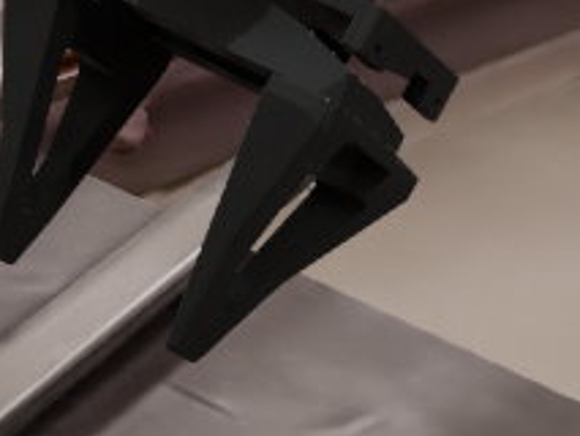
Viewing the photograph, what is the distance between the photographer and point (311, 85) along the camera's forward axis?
32.51 inches

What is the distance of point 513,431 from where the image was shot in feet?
3.646

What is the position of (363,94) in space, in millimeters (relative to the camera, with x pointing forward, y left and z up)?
(833, -19, 32)

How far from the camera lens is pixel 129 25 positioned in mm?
896

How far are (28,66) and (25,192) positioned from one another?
36mm

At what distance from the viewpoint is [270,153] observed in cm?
83.1

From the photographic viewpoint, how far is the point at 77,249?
1.222m

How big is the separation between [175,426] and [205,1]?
28.7cm

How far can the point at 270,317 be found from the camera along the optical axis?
3.870 feet

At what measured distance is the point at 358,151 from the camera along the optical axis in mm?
858

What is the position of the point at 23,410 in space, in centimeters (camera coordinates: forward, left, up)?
(108.9, 8.9, -6.4)

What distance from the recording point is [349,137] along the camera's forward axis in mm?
835
